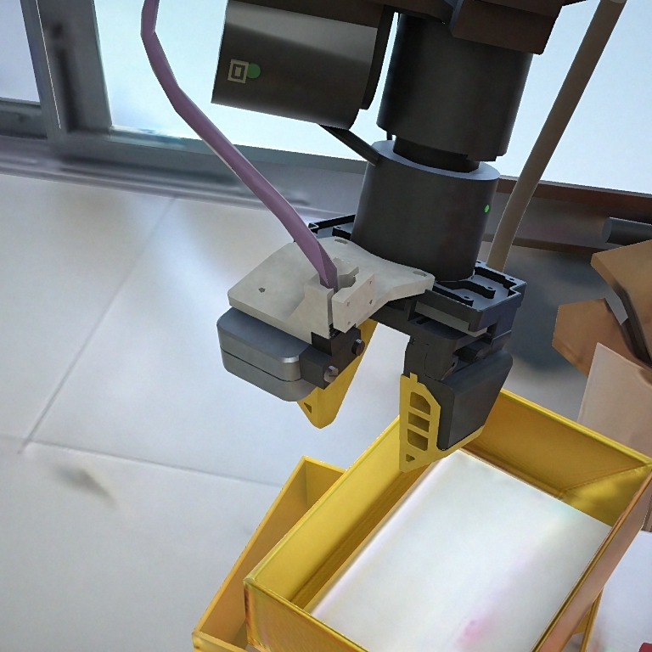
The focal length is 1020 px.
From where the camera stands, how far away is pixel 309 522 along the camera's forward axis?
1.562 feet

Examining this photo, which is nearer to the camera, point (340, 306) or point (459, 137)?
point (340, 306)

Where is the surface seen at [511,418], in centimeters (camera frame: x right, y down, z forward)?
(9.9, 4.9, 54.2)

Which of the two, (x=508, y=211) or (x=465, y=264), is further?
(x=508, y=211)

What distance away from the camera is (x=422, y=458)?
0.46m

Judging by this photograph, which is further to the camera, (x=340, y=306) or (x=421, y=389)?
(x=421, y=389)

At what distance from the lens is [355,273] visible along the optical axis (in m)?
0.37

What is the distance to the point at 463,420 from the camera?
44.5cm

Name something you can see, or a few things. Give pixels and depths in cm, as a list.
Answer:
- long thin rod (602, 31): 83.3 cm

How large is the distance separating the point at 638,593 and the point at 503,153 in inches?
10.68

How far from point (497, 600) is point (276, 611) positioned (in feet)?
0.38

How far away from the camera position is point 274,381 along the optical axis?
1.288 ft

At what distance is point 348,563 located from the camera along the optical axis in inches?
20.11

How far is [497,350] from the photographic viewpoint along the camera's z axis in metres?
0.47

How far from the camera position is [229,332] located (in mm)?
394

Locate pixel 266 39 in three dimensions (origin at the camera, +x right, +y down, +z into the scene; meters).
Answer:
(-0.023, -0.108, 0.385)

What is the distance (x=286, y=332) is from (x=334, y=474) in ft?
0.63

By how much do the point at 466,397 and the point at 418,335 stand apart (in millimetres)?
37
